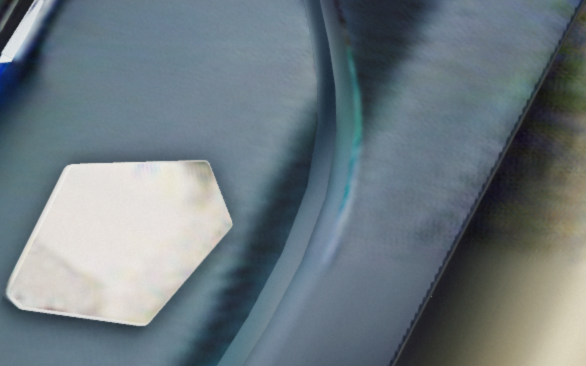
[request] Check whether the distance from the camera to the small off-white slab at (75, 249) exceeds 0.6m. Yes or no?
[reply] Yes.
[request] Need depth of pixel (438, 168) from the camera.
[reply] It's about 1.125m away.
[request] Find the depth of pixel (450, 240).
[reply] The depth is 1.117m.
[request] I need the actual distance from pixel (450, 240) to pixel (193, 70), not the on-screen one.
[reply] Looks like 0.149m.
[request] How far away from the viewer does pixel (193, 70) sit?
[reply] I'd say 1.118m.
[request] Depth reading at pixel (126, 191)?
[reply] The camera is 1.086m from pixel (126, 191).
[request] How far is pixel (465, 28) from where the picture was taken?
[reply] It's roughly 1.146m from the lens.
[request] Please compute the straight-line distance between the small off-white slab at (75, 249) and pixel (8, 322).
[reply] It comes to 0.046m.
